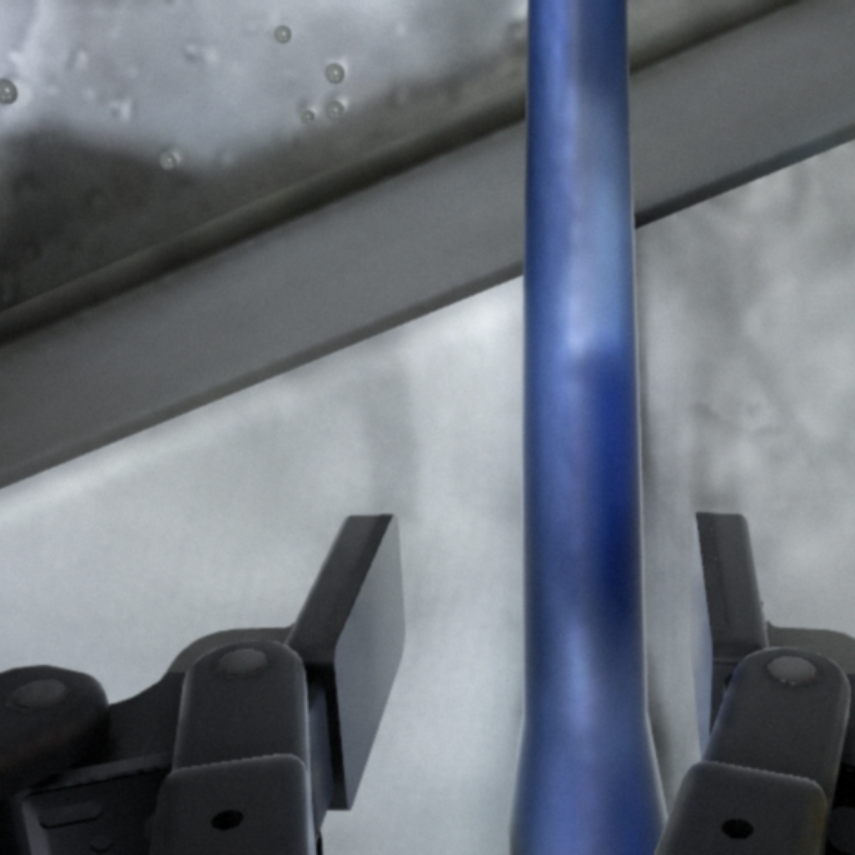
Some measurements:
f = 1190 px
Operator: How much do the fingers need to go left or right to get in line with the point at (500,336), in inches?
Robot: 0.3 inches to the left
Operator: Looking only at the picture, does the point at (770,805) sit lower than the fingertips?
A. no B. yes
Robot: B
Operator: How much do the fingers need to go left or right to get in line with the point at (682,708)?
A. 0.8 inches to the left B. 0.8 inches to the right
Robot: B
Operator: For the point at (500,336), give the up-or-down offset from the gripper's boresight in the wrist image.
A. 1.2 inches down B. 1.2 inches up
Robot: B
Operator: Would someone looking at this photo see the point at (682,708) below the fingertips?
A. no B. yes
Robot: B
